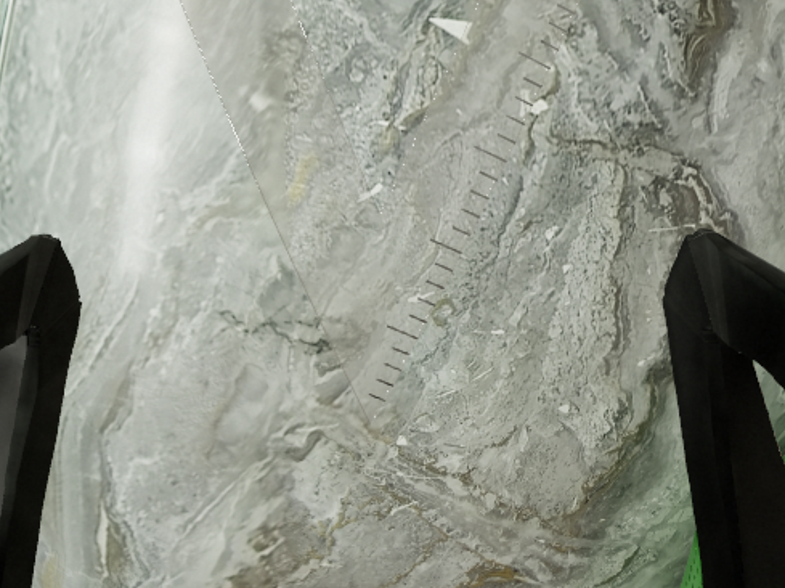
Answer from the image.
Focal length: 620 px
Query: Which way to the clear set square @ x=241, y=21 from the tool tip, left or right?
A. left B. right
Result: A.
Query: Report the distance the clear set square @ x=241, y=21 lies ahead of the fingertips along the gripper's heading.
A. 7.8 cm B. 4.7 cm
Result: B.
